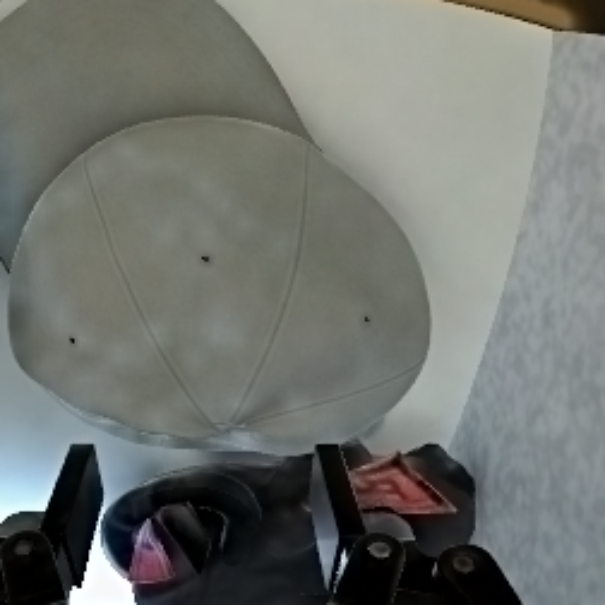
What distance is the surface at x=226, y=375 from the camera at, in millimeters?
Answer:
164 millimeters
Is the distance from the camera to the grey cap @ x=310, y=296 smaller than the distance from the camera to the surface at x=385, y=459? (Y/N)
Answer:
Y
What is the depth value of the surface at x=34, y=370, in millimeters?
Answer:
176 millimeters
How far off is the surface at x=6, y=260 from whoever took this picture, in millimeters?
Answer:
224 millimeters
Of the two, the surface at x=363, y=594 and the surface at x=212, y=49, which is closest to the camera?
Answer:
the surface at x=363, y=594
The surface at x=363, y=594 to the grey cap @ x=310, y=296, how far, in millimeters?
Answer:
101 millimeters
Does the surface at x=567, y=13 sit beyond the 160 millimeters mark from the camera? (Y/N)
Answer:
Y
